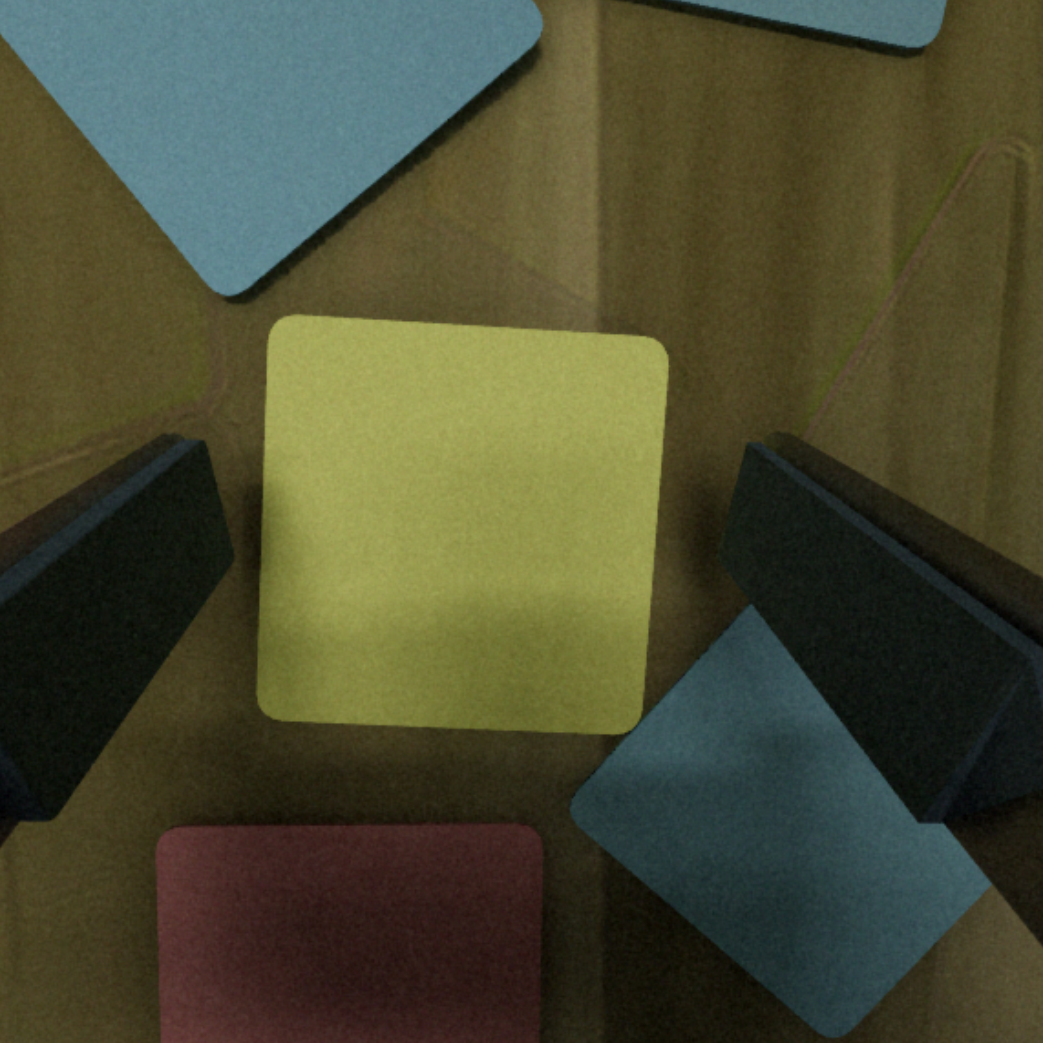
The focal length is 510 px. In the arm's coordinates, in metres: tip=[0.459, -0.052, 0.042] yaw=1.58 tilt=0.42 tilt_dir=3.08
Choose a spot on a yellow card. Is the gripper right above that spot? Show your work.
Yellow card: at (474, 574)
Spot straight below the gripper: (468, 494)
Gap right in the image ≈ 0.001 m
Gap up in the image ≈ -0.015 m
Image right, in the arm's axes = (cos(yaw), sin(yaw)) = (cos(1.58), sin(1.58)) = (-0.009, 1.000)
Image up, in the arm's axes = (-sin(yaw), cos(yaw)) = (-1.000, -0.009)
Move = gap right × image right + gap up × image up = 0.001 × (-0.009, 1.000) + (-0.015) × (-1.000, -0.009) = (0.015, 0.001) m
New position = tip + move = (0.459, -0.052) + (0.015, 0.001) = (0.474, -0.051) m
Distance to move = √(0.015² + 0.001²) = 0.015 m
Lined up (within 0.02 m)? 0.015 < 0.02, so yes
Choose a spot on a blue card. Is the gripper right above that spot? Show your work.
Blue card: at (278, 22)
Spot straight below the gripper: (468, 494)
Gap right in the image ≈ -0.034 m
Gap up in the image ≈ 0.086 m
Image right, in the arm's axes = (cos(yaw), sin(yaw)) = (cos(1.58), sin(1.58)) = (-0.009, 1.000)
Image up, in the arm's axes = (-sin(yaw), cos(yaw)) = (-1.000, -0.009)
Move = gap right × image right + gap up × image up = -0.034 × (-0.009, 1.000) + 0.086 × (-1.000, -0.009) = (-0.086, -0.035) m
New position = tip + move = (0.459, -0.052) + (-0.086, -0.035) = (0.373, -0.087) m
Distance to move = √((-0.086)² + (-0.035)²) = 0.093 m
Lined up (within 0.02 m)? 0.093 ≥ 0.02, so no
